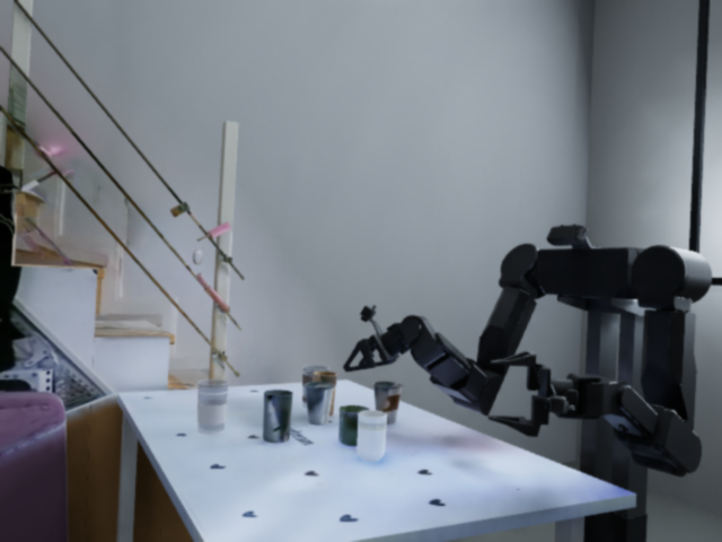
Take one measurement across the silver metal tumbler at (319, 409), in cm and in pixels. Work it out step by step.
Actual span ≈ 12.3 cm
Edge pixels: (319, 381), (319, 425)
Span in the image = 425 − 381 = 44 px
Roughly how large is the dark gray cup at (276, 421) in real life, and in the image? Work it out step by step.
Actual span ≈ 12.8 cm
Edge pixels: (276, 442), (278, 389)
Span in the image = √((278 − 276)² + (442 − 389)²) = 53 px
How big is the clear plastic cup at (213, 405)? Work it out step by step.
Actual span ≈ 13.8 cm
Edge pixels: (213, 379), (213, 434)
Span in the image = 434 − 379 = 55 px
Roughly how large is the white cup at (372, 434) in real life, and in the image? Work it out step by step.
Actual span ≈ 11.2 cm
Edge pixels: (372, 410), (372, 461)
Span in the image = 461 − 410 = 51 px
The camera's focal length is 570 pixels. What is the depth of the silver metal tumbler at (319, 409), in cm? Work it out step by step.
Distance = focal length × actual span / span in the image = 570 × 12.3 / 44 = 159.3 cm
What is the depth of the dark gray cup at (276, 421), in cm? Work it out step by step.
Distance = focal length × actual span / span in the image = 570 × 12.8 / 53 = 137.7 cm
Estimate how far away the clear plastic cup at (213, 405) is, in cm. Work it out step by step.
Distance = focal length × actual span / span in the image = 570 × 13.8 / 55 = 143.0 cm
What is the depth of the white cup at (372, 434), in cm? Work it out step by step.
Distance = focal length × actual span / span in the image = 570 × 11.2 / 51 = 125.2 cm
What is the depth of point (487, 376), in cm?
143.6
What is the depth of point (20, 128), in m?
1.64
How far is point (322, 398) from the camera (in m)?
1.50
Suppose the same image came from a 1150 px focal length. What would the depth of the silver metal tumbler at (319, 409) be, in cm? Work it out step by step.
Distance = focal length × actual span / span in the image = 1150 × 12.3 / 44 = 321.5 cm
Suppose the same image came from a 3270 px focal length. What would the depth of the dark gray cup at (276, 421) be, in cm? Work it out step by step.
Distance = focal length × actual span / span in the image = 3270 × 12.8 / 53 = 789.7 cm
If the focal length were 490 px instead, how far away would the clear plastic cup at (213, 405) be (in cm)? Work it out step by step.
Distance = focal length × actual span / span in the image = 490 × 13.8 / 55 = 122.9 cm
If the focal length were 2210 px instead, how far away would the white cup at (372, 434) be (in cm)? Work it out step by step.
Distance = focal length × actual span / span in the image = 2210 × 11.2 / 51 = 485.3 cm
